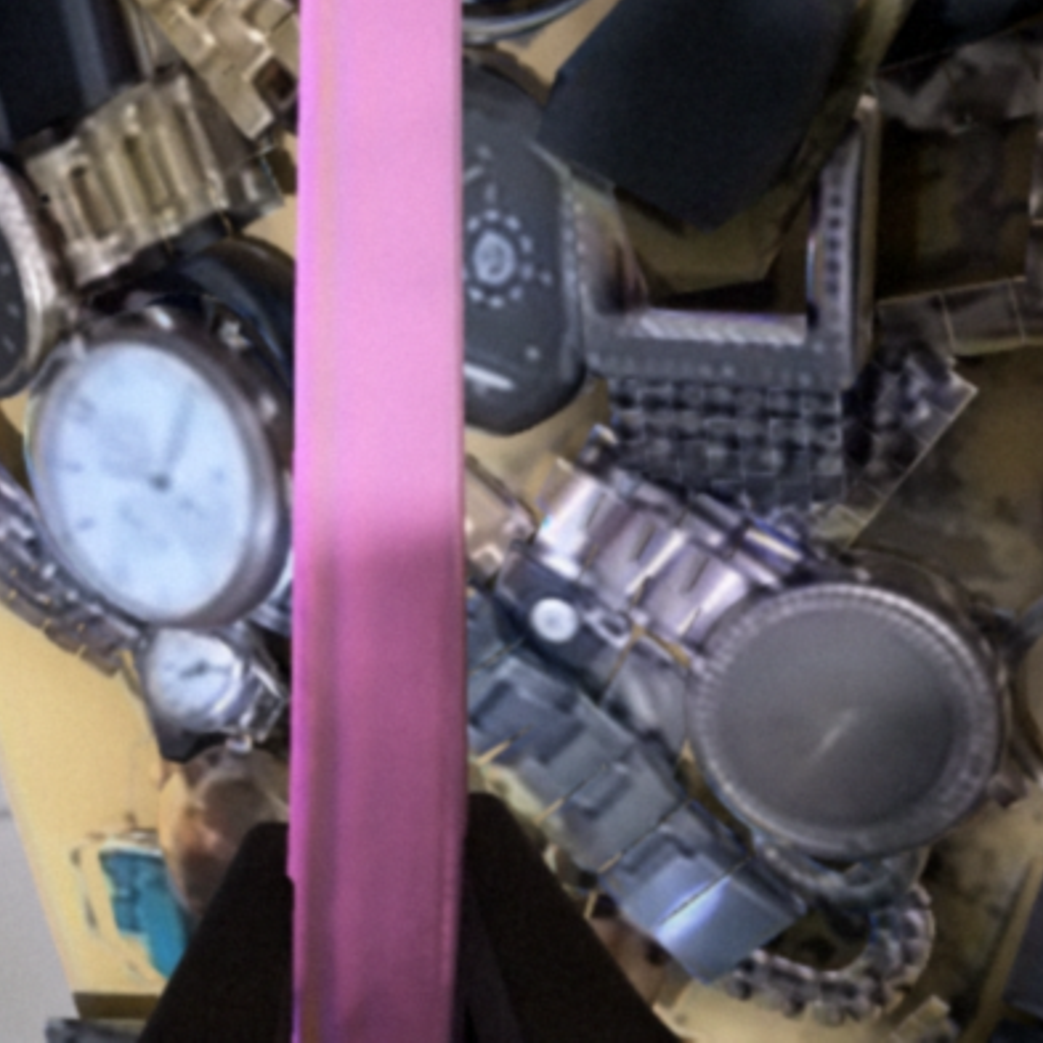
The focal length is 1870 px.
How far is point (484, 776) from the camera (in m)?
0.277
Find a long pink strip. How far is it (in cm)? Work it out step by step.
Position in the image: (391, 601)
Endpoints: (294, 468), (463, 470)
Size in pixels = sqrt((463 - 294)**2 + (470 - 468)**2) = 169 px
Physical size ~ 1.1 cm
Distance = focal length * physical size / size in pixels = 1870 * 1.1 / 169 = 12.2 cm
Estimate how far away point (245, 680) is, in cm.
28.5
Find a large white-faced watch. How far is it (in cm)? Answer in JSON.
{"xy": [120, 460], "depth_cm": 27.2}
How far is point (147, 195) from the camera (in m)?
0.264
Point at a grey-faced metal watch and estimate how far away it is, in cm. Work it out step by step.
Position in the image: (832, 717)
Endpoints: (578, 586), (1026, 783)
Size in pixels = sqrt((1026 - 578)**2 + (783 - 586)**2) = 489 px
Physical size ~ 6.5 cm
Distance = focal length * physical size / size in pixels = 1870 * 6.5 / 489 = 24.9 cm
